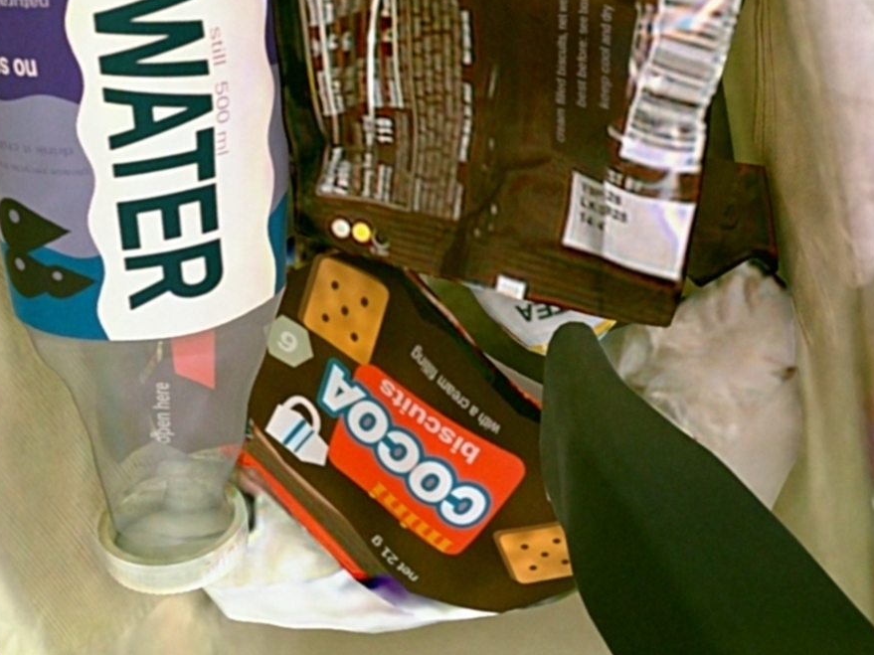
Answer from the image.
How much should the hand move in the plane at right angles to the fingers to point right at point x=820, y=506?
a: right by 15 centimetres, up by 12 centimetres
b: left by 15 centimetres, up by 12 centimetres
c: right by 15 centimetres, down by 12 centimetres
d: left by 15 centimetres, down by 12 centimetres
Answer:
c
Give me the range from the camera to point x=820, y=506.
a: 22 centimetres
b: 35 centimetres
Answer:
b
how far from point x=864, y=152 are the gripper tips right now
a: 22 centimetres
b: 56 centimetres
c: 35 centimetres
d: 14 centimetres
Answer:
d
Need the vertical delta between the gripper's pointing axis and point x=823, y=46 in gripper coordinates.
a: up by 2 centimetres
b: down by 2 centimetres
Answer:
a
